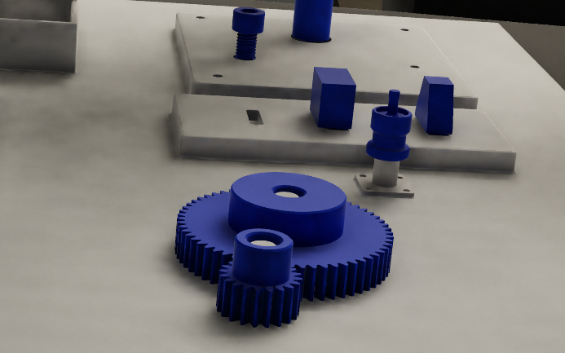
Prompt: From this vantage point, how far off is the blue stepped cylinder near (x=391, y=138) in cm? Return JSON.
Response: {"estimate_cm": 51.5}

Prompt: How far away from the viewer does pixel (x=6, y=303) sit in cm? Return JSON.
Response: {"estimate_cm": 41.4}

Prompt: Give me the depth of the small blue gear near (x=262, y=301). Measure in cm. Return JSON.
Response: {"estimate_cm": 41.4}

